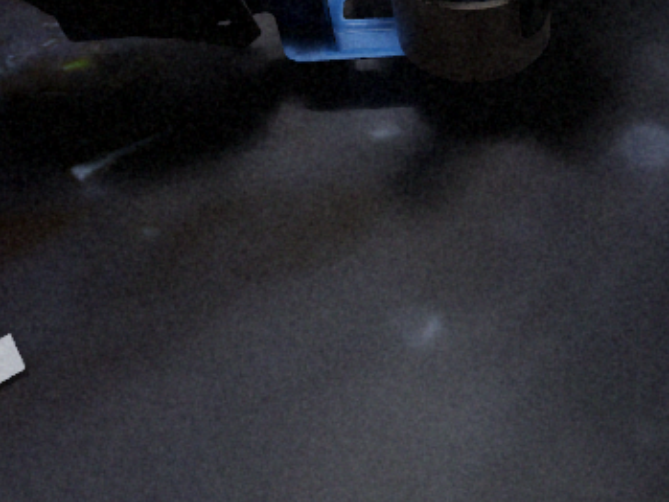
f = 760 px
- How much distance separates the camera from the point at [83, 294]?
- The depth is 41.0cm.
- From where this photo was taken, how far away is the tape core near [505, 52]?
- Looks like 37.6cm.
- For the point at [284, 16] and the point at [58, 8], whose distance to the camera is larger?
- Farther: the point at [284, 16]
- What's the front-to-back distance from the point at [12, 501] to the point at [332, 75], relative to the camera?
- It's 11.0cm deeper.
